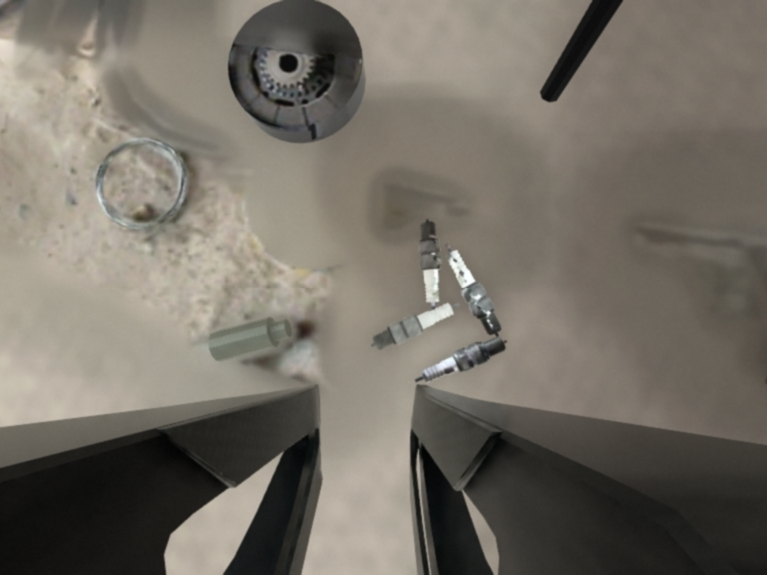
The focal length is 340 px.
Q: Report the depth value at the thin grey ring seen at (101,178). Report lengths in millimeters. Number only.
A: 311
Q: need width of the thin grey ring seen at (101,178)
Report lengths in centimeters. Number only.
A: 8.6
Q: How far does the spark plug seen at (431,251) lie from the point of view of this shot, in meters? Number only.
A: 0.277
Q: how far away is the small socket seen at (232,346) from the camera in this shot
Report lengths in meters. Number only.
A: 0.273
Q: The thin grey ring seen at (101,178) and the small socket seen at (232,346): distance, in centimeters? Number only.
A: 20.6
